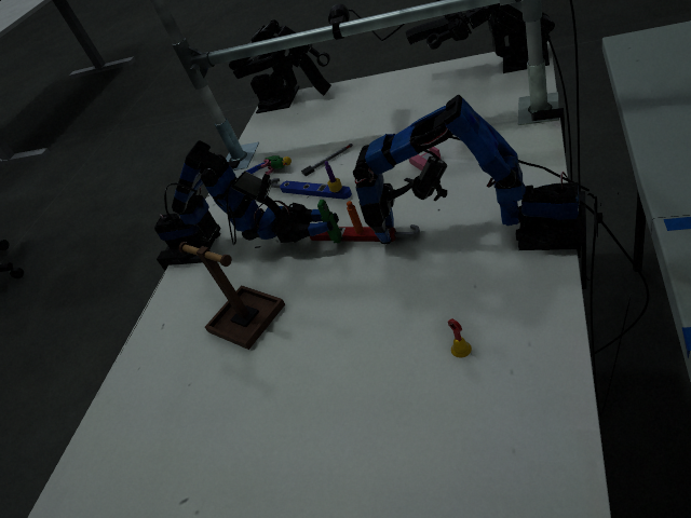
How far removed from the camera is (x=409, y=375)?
2.538ft

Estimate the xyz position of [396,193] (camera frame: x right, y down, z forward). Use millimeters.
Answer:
(83, -105, 903)

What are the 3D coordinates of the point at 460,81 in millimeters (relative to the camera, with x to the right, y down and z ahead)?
(268, -413, 1304)

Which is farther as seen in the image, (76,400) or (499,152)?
(76,400)

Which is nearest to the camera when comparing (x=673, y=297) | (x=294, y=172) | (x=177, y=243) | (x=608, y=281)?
(x=673, y=297)

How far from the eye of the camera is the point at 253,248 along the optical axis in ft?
3.560

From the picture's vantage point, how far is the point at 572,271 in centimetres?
81.6

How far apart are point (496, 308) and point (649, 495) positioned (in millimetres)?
782

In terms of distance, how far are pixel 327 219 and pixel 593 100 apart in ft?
6.078

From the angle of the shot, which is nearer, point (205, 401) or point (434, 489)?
point (434, 489)

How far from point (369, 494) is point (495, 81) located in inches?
37.42

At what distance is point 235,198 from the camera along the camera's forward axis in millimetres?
994

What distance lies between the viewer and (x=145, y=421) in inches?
33.72

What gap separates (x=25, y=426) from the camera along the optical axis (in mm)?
1989

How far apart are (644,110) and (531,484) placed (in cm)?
74.4

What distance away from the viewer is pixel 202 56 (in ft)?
3.829

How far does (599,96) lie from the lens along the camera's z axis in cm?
236.4
